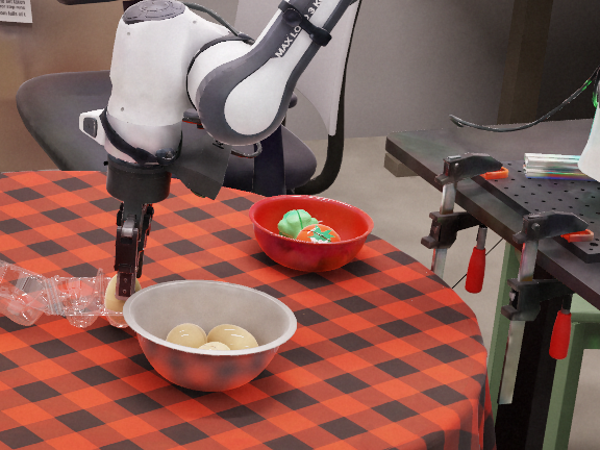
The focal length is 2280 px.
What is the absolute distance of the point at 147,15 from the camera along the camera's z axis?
8.363ft

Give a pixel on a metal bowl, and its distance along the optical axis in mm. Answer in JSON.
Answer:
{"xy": [221, 298], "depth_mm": 2673}

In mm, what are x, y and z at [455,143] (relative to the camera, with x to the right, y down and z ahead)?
(214, -112, 3132)

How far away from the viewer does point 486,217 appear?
9.532ft

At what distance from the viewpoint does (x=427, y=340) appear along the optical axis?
9.075ft

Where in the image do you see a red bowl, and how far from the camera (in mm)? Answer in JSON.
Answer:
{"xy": [356, 221], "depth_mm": 2984}

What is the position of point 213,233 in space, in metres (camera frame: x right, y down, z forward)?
(-0.114, 0.012, 3.002)

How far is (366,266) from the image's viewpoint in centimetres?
295.5

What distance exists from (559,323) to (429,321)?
0.555ft

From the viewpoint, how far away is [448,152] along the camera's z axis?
10.151ft

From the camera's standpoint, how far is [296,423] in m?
2.53

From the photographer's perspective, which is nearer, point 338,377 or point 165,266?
point 338,377

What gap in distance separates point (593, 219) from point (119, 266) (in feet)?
2.08

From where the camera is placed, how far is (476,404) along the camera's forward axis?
103.99 inches

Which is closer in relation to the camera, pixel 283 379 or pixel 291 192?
pixel 283 379

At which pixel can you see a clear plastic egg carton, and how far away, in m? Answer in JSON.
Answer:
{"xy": [19, 283], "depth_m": 2.743}

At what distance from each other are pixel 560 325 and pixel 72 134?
1410 mm

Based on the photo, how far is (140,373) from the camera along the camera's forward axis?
2604 millimetres

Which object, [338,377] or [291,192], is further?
[291,192]

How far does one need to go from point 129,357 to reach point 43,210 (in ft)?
1.44
